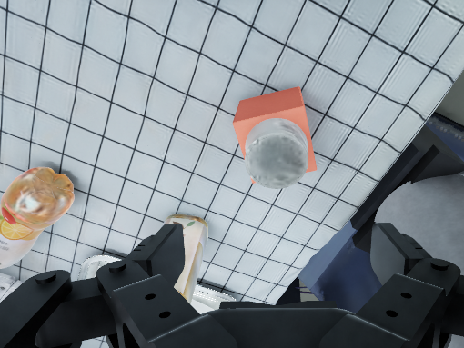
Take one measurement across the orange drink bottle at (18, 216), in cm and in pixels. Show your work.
Actual size ≈ 6.6 cm
Edge pixels: (1, 200), (38, 236)
Size in the image = √((38 − 1)² + (236 − 200)²) = 52 px
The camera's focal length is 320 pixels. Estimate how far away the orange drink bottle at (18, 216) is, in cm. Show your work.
Depth = focal length × actual size / size in the image = 320 × 6.6 / 52 = 40.6 cm
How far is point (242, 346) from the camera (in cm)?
7.0
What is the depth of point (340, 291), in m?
0.656
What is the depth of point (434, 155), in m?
0.385
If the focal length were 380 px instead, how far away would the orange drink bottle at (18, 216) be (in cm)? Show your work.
Depth = focal length × actual size / size in the image = 380 × 6.6 / 52 = 48.2 cm
